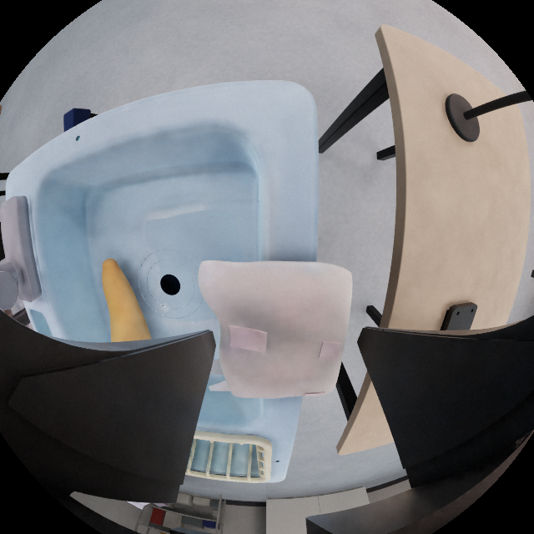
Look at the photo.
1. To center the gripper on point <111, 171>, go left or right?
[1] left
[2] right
[1] left
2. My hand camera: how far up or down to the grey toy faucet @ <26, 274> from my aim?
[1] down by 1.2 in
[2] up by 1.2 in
[2] up by 1.2 in
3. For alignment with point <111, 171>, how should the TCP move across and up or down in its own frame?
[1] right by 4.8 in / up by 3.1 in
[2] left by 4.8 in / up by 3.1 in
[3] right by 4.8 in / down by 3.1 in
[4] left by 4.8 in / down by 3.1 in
[2] left by 4.8 in / up by 3.1 in
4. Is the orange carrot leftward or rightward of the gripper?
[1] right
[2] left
[2] left
